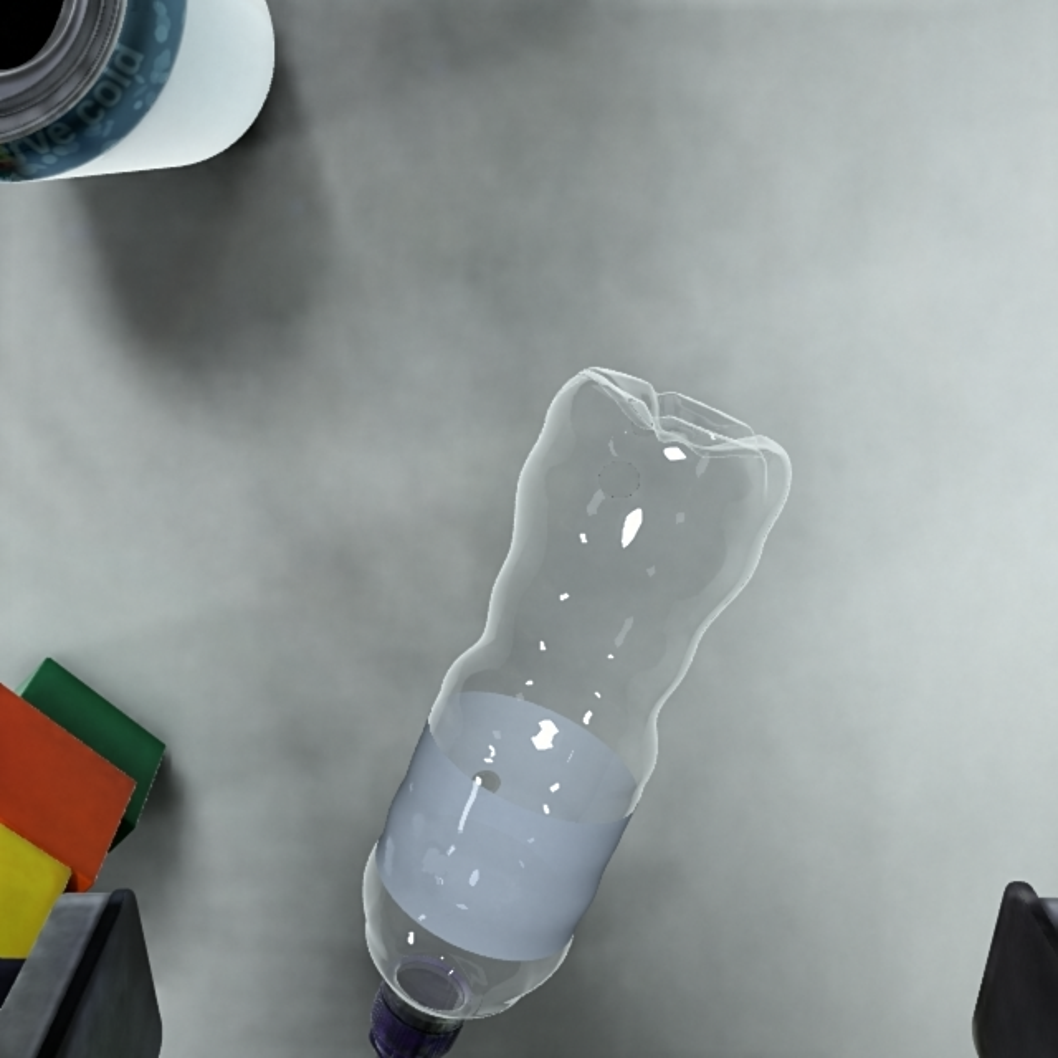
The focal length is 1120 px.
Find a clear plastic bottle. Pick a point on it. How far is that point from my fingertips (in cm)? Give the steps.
Where the fingertips would meet: pixel (563, 868), depth ≈ 12.5 cm
Clear plastic bottle: pixel (615, 533), depth ≈ 30.1 cm
Forward = object depth - fingertip depth = 30.1 - 12.5 = 17.6 cm
Right of the fingertips ≈ 1.9 cm
Down from the fingertips ≈ -3.7 cm
Distance = sqrt(forward^2 + right^2 + down^2) = sqrt(17.6^2 + 1.9^2 + (-3.7)^2) = 18.1 cm
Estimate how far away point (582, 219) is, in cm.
34.2
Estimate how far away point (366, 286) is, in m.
0.342
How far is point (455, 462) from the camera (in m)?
0.363
